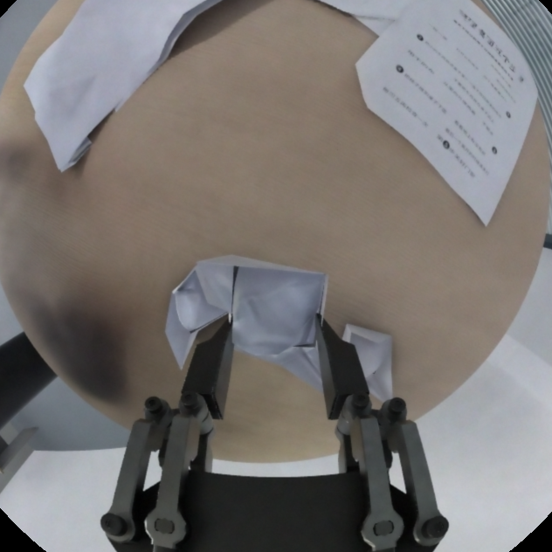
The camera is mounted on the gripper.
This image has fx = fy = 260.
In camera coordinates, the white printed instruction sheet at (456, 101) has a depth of 16.8cm.
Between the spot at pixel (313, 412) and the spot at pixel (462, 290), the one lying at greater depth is the spot at pixel (313, 412).
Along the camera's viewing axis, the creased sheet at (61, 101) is 16.0cm out.
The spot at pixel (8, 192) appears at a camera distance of 19.5cm.
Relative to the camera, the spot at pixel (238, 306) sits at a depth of 12.8cm.
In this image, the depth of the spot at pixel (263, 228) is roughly 20.9cm.
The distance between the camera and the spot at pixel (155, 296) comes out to 22.7cm.
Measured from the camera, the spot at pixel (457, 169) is 18.8cm away.
